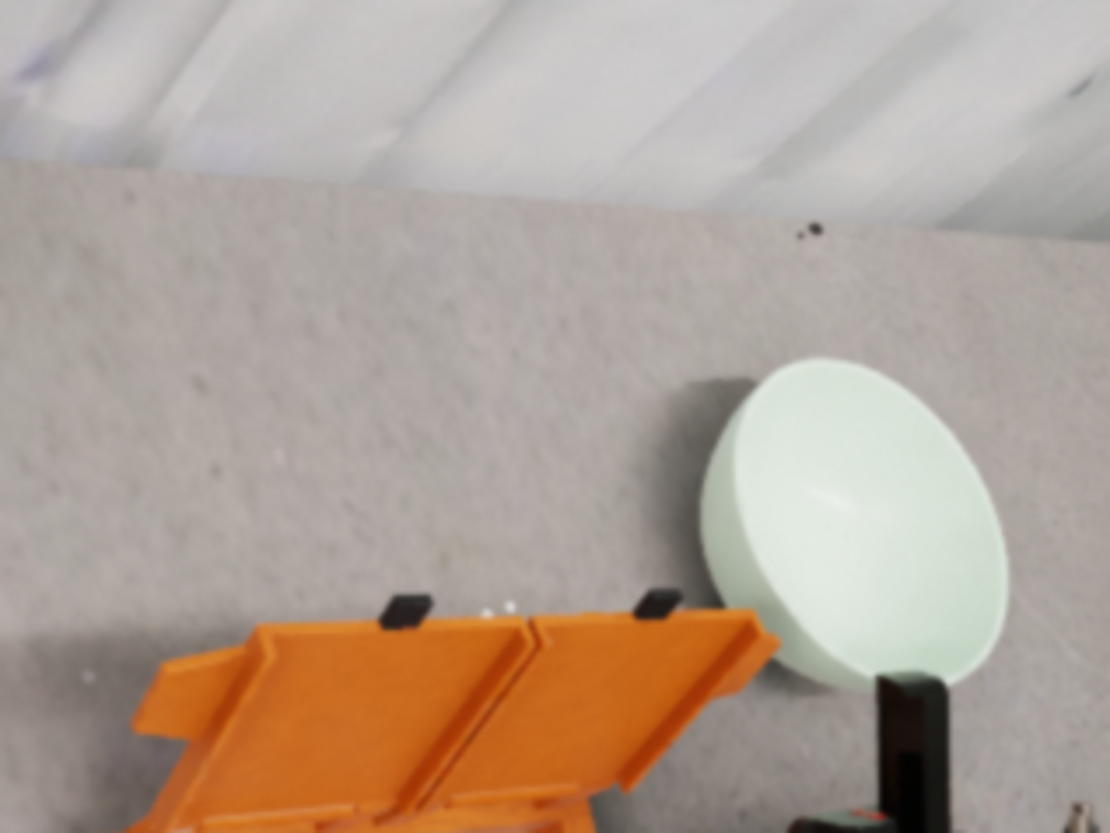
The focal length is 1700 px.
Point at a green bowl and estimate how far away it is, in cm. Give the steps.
Location: (828, 526)
Endpoints: (740, 406), (972, 671)
Apparent span = sqrt((972 - 740)^2 + (671 - 406)^2) = 352 px
Physical span: about 12.8 cm
Depth = focal length * physical span / apparent span = 1700 * 12.8 / 352 = 61.8 cm
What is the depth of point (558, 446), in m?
0.627
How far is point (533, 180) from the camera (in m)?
0.703
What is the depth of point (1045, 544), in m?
0.742
